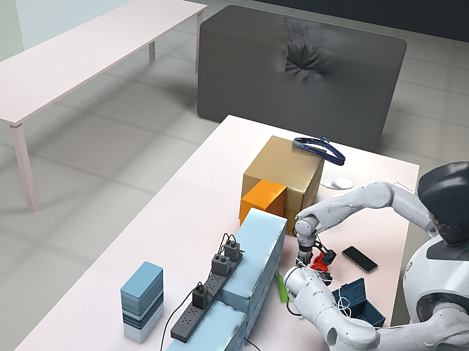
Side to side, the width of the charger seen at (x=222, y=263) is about 0.07 m.
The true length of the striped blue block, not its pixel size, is 0.30 m.
